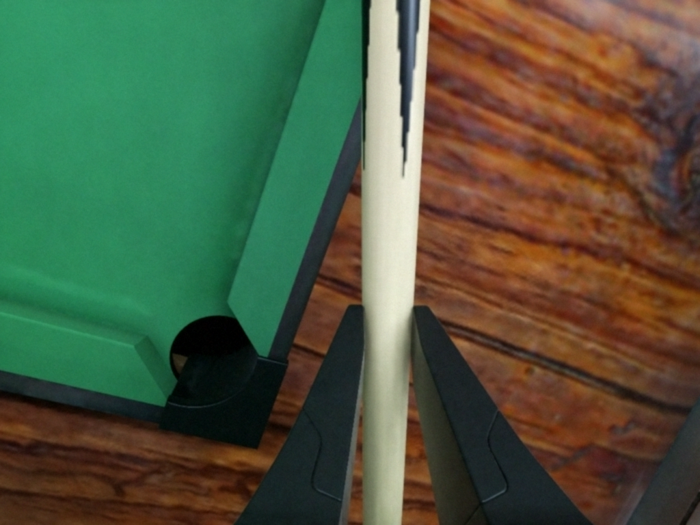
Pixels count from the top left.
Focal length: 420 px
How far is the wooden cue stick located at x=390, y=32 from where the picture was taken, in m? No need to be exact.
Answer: 0.09 m
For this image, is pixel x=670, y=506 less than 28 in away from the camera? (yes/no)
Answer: Yes
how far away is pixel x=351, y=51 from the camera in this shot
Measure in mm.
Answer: 138 mm
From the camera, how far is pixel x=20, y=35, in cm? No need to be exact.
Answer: 14 cm
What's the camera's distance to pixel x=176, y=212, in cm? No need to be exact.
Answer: 16 cm
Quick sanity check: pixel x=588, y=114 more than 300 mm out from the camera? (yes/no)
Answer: No
